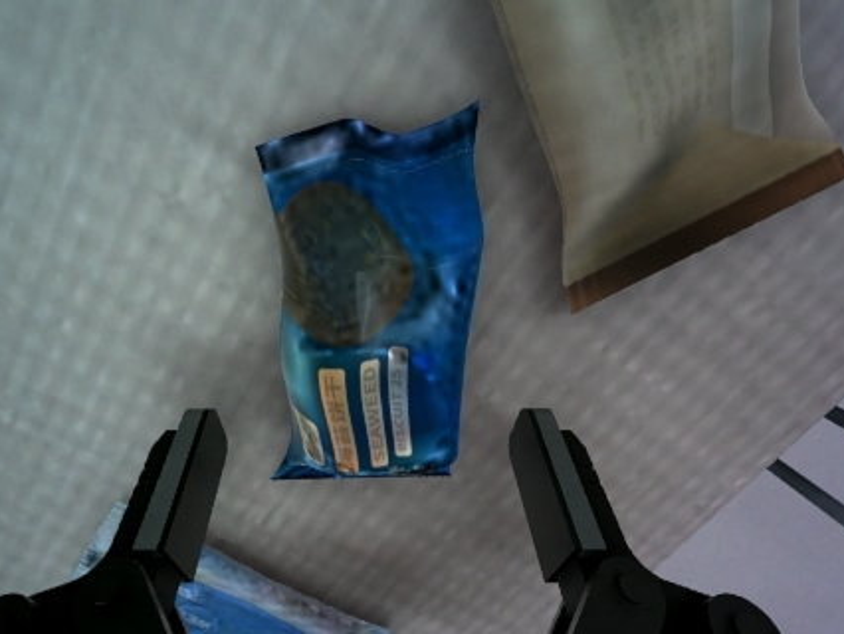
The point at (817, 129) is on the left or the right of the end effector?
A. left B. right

B

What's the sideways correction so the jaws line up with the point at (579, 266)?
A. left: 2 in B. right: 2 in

B

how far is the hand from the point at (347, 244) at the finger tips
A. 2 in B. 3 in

A

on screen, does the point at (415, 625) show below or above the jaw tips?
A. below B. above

A

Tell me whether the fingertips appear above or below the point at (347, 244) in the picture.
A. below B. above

A

